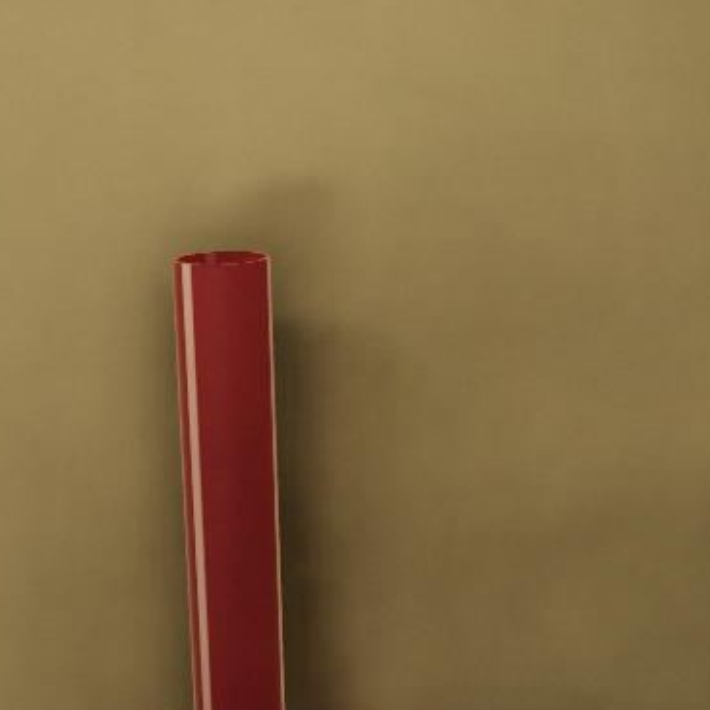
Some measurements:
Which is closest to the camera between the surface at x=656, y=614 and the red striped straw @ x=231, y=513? The red striped straw @ x=231, y=513.
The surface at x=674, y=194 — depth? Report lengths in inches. Approx. 3.7 in.
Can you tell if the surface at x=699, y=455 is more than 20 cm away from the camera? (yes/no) No.
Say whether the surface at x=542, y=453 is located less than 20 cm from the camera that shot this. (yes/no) Yes.
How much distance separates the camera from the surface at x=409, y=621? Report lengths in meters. Approx. 0.100 m.
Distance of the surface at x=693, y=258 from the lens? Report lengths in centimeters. Approx. 9.4 cm.
